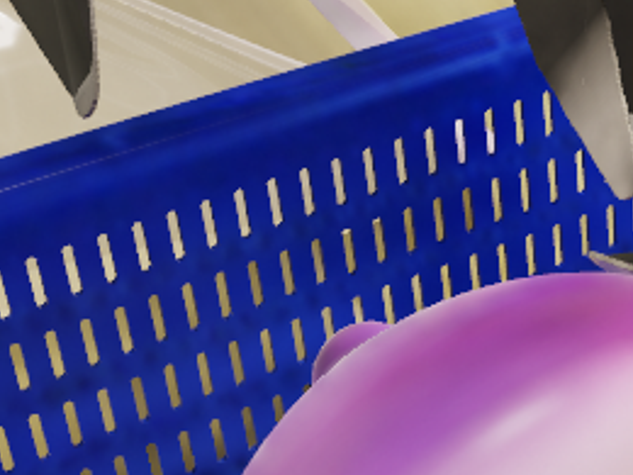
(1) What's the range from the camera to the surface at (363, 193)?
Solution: From the lens, the surface at (363, 193) is about 15.6 in away.
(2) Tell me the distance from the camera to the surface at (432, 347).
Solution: In camera coordinates, the surface at (432, 347) has a depth of 7.8 in.
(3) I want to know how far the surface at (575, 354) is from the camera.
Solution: The surface at (575, 354) sits 7.6 in from the camera.
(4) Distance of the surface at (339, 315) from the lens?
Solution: The distance from the camera to the surface at (339, 315) comes out to 16.0 in.
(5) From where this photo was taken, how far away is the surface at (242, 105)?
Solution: The surface at (242, 105) lies at roughly 14.9 in from the camera.
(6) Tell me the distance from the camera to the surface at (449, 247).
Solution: The estimated depth of the surface at (449, 247) from the camera is 16.2 in.
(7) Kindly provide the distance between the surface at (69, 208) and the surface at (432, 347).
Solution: A string stretched from the surface at (69, 208) to the surface at (432, 347) would measure 7.1 in.
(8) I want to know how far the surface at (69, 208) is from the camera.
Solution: From the lens, the surface at (69, 208) is about 14.4 in away.
